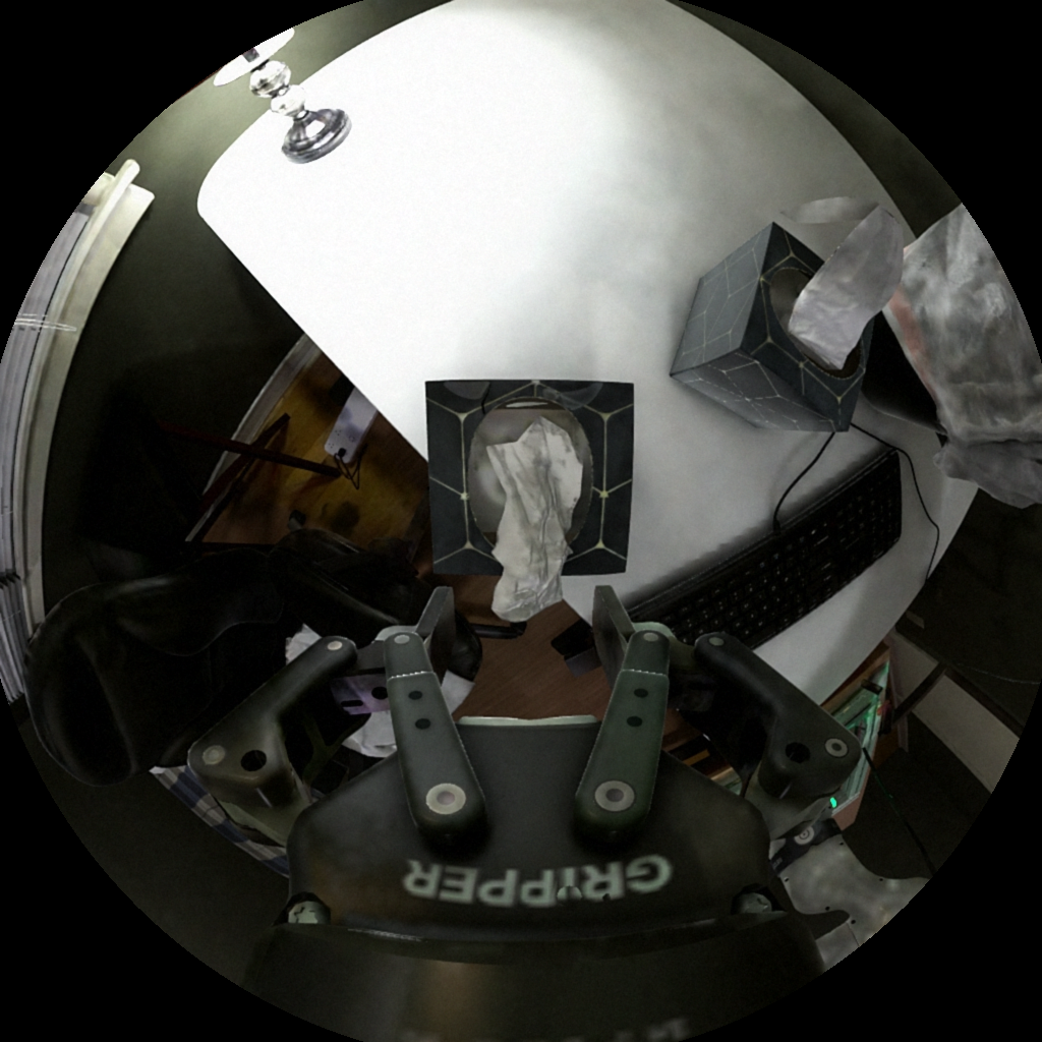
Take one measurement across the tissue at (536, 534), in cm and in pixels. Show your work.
Actual size ≈ 9.5 cm
Edge pixels: (533, 430), (539, 611)
Size in the image = √((539 − 533)² + (611 − 430)²) = 181 px
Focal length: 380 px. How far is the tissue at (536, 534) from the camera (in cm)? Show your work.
Distance from the camera = focal length × actual size / size in the image = 380 × 9.5 / 181 = 19.9 cm
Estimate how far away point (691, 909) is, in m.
0.03
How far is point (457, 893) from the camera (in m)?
0.03
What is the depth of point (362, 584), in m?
0.70
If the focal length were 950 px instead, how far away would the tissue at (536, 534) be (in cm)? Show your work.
Distance from the camera = focal length × actual size / size in the image = 950 × 9.5 / 181 = 49.9 cm
